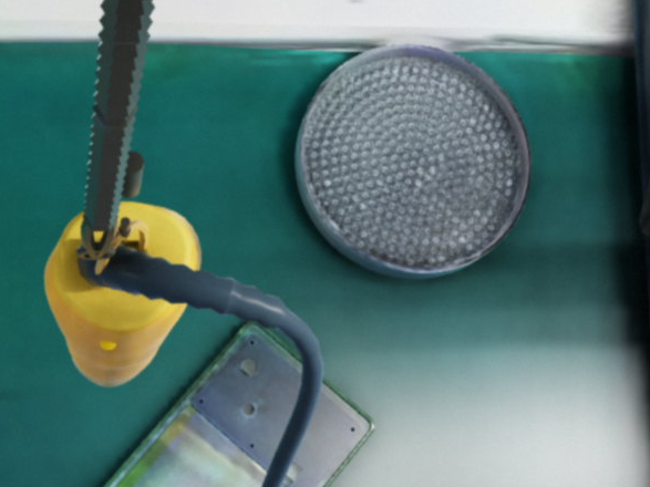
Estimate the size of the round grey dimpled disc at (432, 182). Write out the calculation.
Real size: about 12.0 cm
Endpoints: (327, 77), (495, 245)
Apparent size = sqrt((495 - 327)^2 + (245 - 77)^2) = 238 px
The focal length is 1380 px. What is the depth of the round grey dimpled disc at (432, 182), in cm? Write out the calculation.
Distance from the camera = focal length * real size / apparent size = 1380 * 12.0 / 238 = 69.6 cm
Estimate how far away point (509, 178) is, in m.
0.70
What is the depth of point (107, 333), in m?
0.37
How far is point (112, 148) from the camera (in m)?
0.26
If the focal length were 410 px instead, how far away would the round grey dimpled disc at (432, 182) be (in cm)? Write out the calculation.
Distance from the camera = focal length * real size / apparent size = 410 * 12.0 / 238 = 20.7 cm
